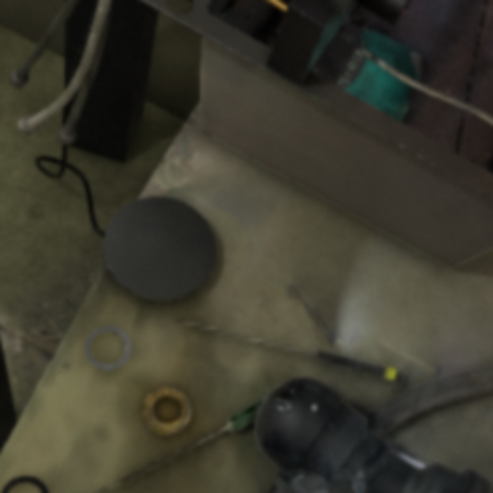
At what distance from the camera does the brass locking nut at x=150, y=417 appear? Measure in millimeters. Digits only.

851

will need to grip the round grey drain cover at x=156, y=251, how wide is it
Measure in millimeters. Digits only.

113

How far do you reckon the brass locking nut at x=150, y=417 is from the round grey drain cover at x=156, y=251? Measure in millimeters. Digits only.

167

